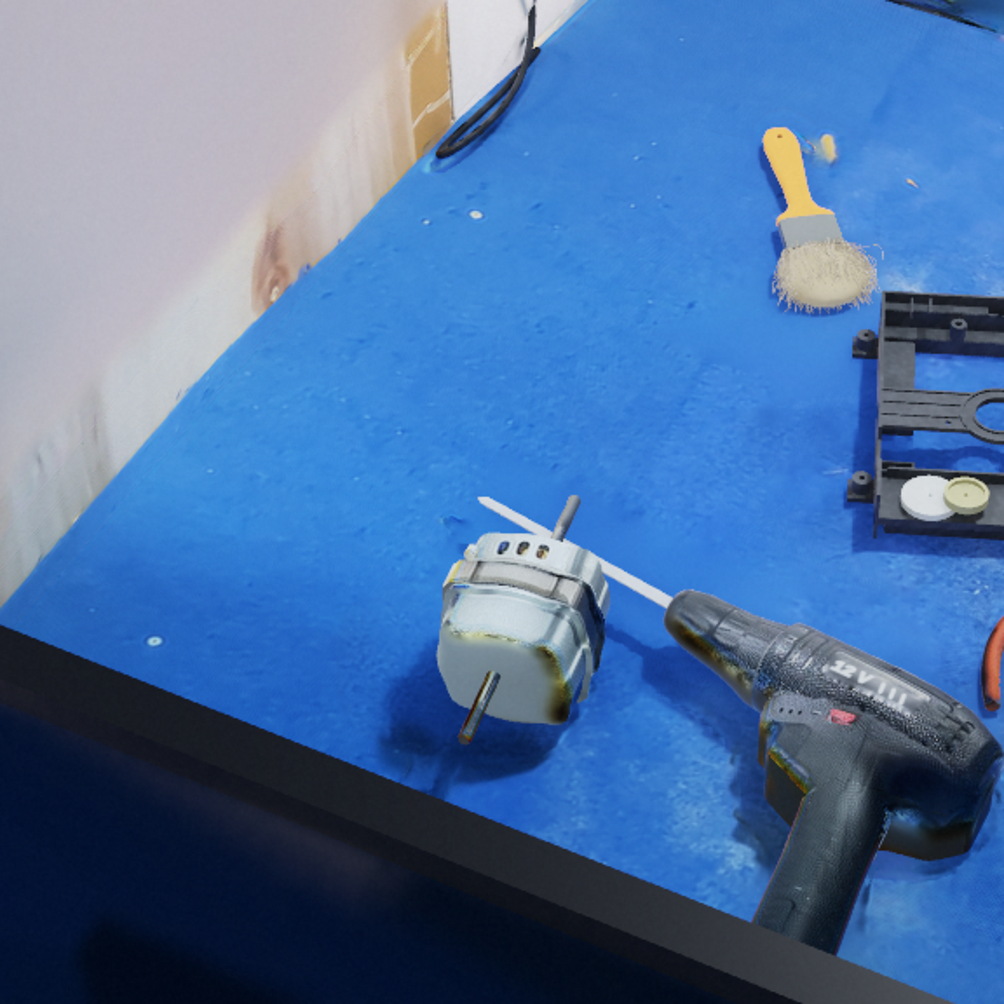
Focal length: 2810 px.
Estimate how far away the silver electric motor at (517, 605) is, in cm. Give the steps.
Actual size: about 9.7 cm
Edges: (497, 533), (550, 724)
Size in the image = sqrt((550 - 497)^2 + (724 - 533)^2) = 198 px
Depth = focal length * actual size / size in the image = 2810 * 9.7 / 198 = 137.7 cm
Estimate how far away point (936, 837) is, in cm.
129.6
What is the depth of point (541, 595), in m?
1.343
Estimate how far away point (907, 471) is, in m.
1.465
